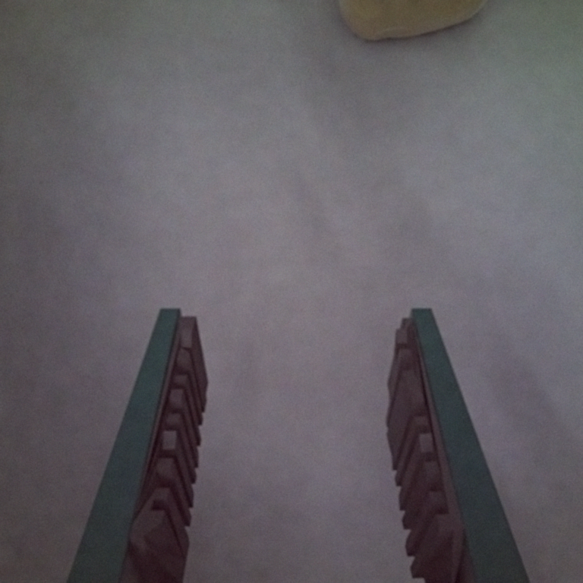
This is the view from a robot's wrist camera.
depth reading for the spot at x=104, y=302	10.5 inches
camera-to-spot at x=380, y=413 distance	10.6 inches
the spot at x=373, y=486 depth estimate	10.5 inches
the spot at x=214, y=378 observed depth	10.5 inches
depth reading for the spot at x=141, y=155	10.6 inches
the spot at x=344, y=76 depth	10.8 inches
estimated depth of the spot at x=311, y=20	10.8 inches
